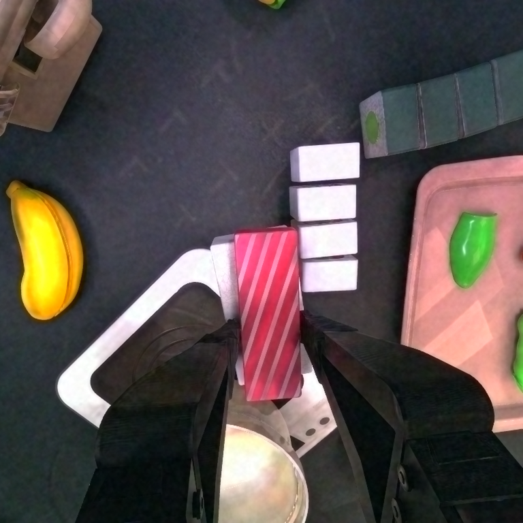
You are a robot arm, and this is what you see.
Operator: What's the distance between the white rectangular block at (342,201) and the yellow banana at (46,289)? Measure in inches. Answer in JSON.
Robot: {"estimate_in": 7.7}
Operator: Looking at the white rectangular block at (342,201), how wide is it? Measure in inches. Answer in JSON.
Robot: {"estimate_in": 0.9}
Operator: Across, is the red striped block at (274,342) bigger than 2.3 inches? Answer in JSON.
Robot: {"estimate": false}
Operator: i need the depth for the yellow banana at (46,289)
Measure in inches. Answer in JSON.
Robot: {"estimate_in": 8.3}
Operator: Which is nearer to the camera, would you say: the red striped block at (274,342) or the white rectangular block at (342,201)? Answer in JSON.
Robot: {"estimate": "red striped block"}
